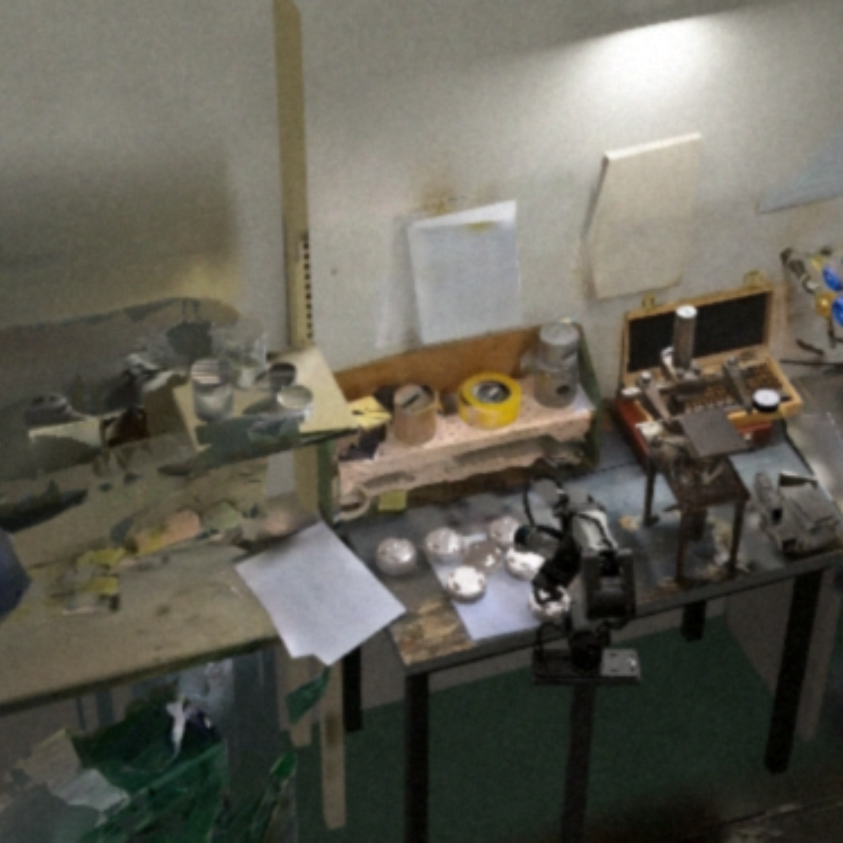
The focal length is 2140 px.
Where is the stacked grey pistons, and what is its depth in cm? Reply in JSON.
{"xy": [562, 391], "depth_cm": 453.0}
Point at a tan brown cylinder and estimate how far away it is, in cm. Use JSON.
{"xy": [418, 418], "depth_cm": 444.3}
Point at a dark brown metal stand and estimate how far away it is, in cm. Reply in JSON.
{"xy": [702, 497], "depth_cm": 426.2}
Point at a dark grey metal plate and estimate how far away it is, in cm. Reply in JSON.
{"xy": [724, 436], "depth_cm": 423.3}
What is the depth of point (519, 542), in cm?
424.3
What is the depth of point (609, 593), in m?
3.870
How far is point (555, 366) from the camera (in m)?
4.493
